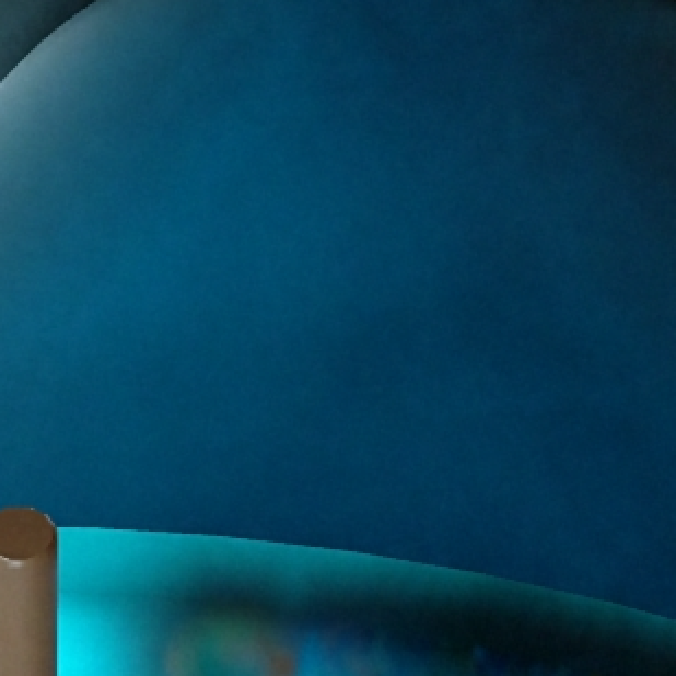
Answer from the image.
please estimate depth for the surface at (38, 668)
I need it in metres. Its depth is about 0.074 metres.
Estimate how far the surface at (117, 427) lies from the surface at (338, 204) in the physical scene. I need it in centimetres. roughly 7.8 centimetres
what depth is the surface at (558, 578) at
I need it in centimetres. 22.0 centimetres or so.
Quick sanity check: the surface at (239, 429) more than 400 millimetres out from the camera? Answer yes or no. no
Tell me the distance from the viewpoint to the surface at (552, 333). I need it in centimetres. Close to 27.7 centimetres.
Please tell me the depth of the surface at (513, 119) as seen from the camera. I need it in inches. Maybe 13.9 inches.
